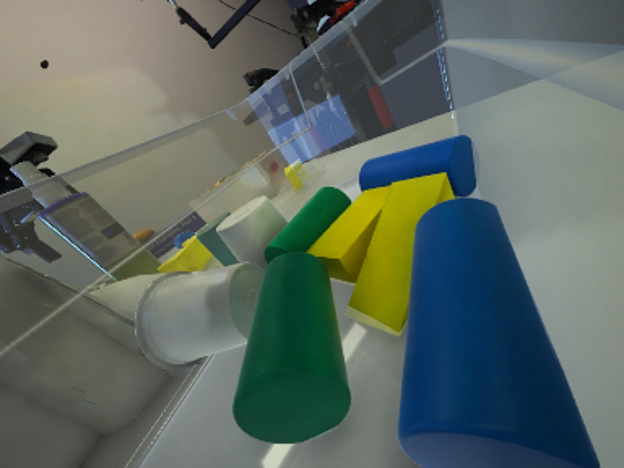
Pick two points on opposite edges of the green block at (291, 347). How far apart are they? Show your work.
Real span ≈ 2.8 cm
Endpoints: (249, 338), (344, 360)
Span in pixels = √((344 - 249)² + (360 - 338)²) = 98 px
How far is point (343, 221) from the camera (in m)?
0.136
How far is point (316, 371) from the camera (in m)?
0.061
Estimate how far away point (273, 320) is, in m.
0.075
